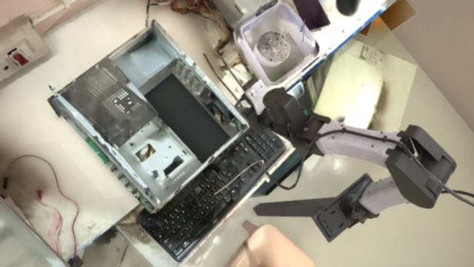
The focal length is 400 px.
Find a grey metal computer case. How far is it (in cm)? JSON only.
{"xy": [178, 134], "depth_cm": 101.8}
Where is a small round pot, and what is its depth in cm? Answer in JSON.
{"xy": [261, 58], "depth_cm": 108.5}
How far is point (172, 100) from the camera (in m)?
1.030
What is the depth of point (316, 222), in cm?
105.6
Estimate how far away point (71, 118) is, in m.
0.962
